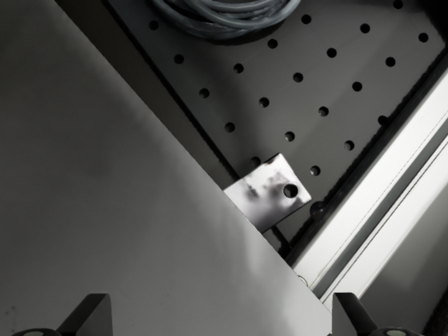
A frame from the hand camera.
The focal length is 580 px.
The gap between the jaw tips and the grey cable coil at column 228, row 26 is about 19.1 cm.
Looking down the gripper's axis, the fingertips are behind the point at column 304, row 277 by 11.8 cm.
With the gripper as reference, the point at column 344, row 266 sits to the right.
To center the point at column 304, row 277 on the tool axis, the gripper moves 3.8 cm right and 1.8 cm down.
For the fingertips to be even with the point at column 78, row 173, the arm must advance 11.9 cm.
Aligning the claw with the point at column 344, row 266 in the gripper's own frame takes 5.9 cm right and 1.3 cm down.
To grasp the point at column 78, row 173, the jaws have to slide left.
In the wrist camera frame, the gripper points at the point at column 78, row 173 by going up.
